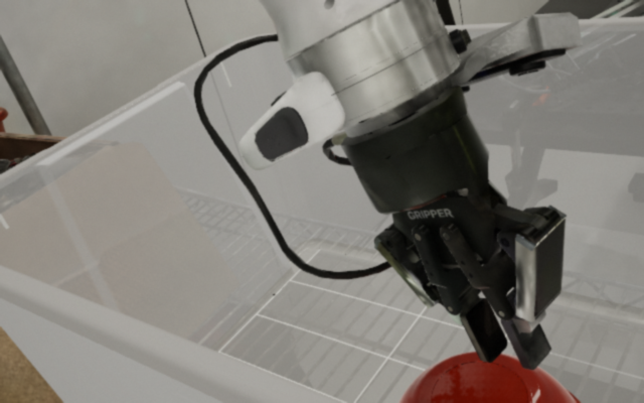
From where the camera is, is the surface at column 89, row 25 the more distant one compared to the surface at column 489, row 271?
yes
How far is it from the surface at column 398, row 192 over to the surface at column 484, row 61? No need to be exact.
9 cm
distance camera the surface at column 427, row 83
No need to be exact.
33 cm
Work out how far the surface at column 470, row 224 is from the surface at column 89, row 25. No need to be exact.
110 cm
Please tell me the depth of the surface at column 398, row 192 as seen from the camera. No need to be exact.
35 cm
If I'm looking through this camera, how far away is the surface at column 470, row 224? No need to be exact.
36 cm
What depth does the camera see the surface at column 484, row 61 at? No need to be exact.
37 cm
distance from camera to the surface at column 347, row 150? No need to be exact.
36 cm
